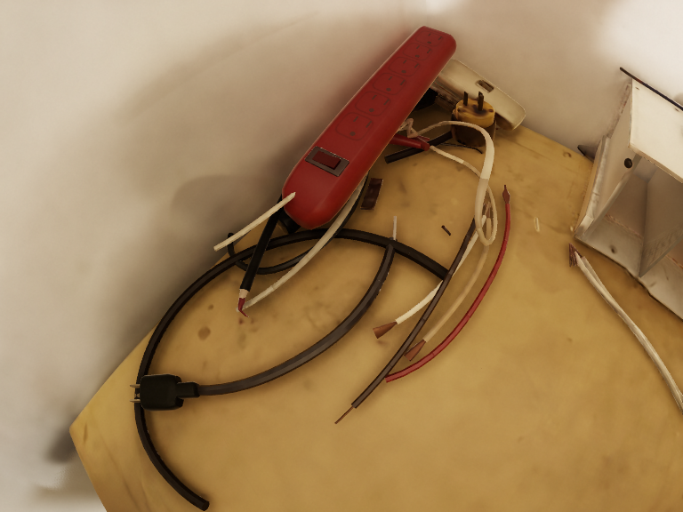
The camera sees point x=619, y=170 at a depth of 169 mm.
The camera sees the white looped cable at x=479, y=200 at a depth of 199 mm.
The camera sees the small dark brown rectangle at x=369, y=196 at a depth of 285 mm.
